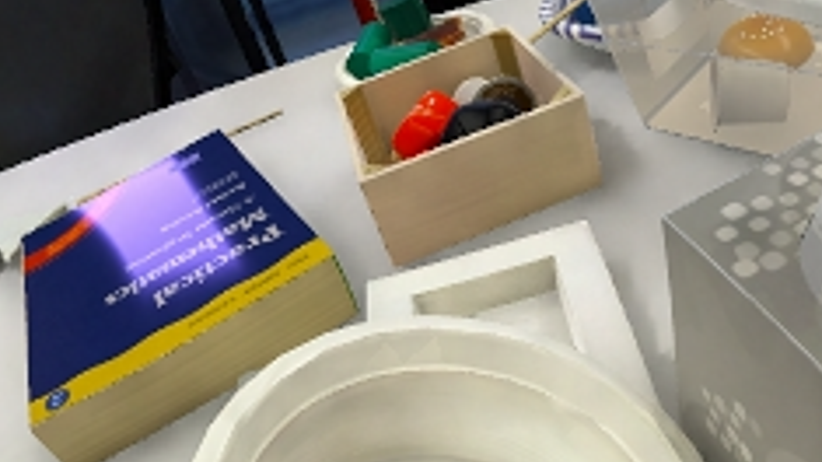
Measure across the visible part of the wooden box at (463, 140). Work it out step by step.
Real span ≈ 13.0 cm
Endpoints: (360, 182), (583, 92)
Span in the image = √((583 − 360)² + (182 − 92)²) = 240 px
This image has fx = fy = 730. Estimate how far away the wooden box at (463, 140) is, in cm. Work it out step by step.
Depth = focal length × real span / span in the image = 730 × 13.0 / 240 = 39.5 cm
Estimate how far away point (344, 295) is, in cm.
38.4
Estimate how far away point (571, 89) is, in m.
0.38
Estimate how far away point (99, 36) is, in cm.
98.0
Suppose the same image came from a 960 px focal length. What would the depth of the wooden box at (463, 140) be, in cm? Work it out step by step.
Depth = focal length × real span / span in the image = 960 × 13.0 / 240 = 52.0 cm
